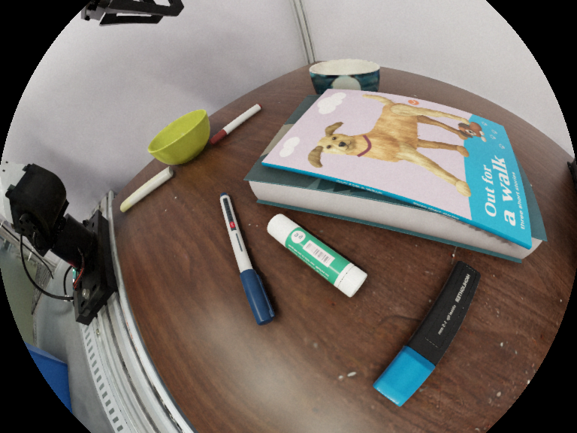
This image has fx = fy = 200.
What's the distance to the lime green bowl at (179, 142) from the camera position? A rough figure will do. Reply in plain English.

Relative to the camera, the lime green bowl at (179, 142) sits at a depth of 24 cm.

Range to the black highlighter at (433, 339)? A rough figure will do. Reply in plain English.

Looking through the camera, the black highlighter at (433, 339) is about 8 cm away.

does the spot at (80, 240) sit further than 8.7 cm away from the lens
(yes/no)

Yes

